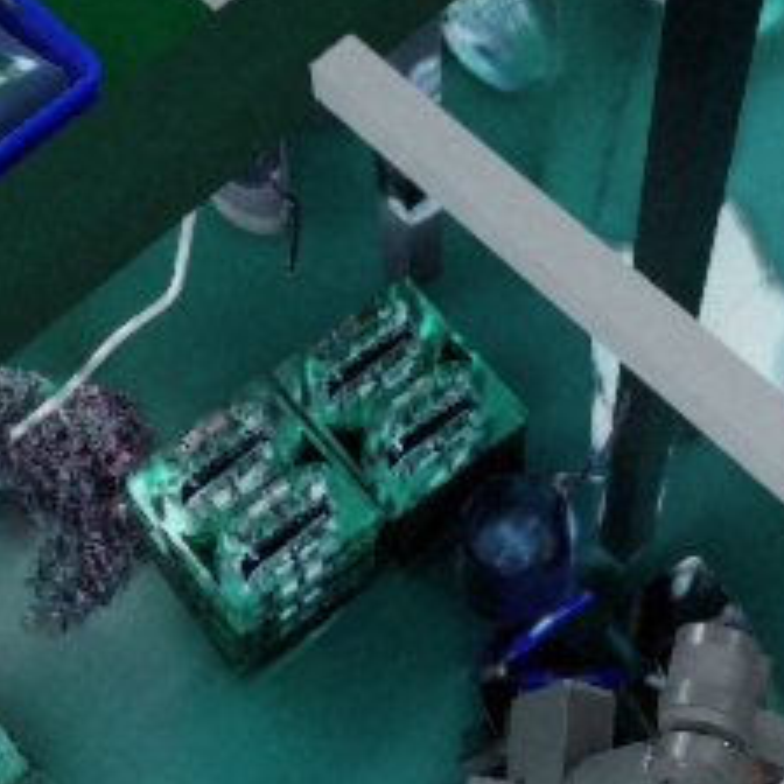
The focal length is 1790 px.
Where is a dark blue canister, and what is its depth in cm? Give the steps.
Location: (523, 540)
Opposite edges: (458, 549), (573, 556)
Apparent span = √((573 - 458)² + (556 - 549)²) = 115 px
Actual span ≈ 10.0 cm
Depth = focal length · actual span / apparent span = 1790 · 10.0 / 115 = 155.7 cm
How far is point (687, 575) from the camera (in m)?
1.580
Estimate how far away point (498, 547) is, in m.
1.580
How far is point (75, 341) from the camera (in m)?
1.863
